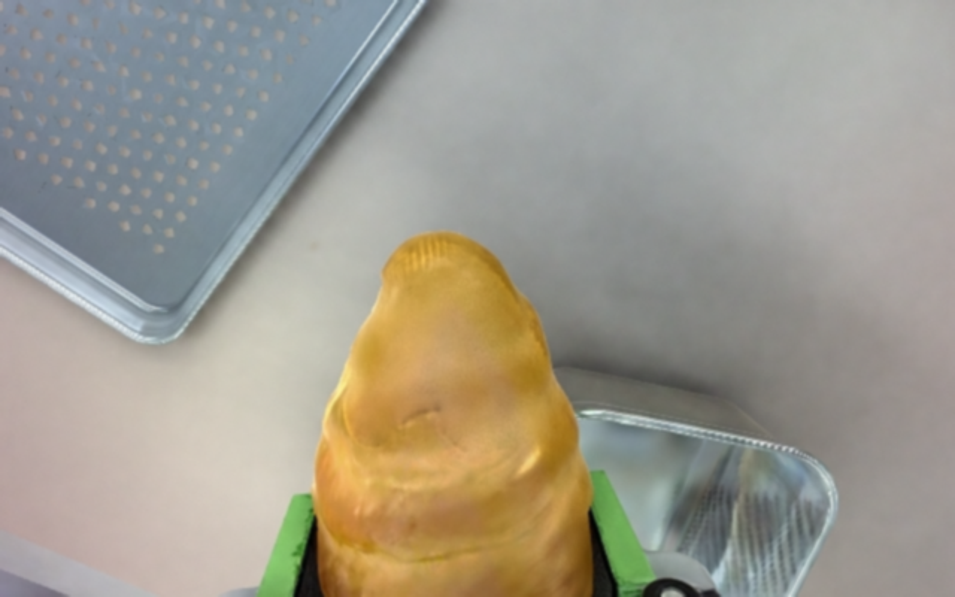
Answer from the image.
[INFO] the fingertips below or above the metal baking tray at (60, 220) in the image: below
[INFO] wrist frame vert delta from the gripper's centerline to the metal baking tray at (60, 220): up by 2.3 inches
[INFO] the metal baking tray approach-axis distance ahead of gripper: 3.8 inches
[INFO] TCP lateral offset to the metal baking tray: left by 5.8 inches
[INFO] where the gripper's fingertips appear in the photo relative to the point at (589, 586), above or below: above
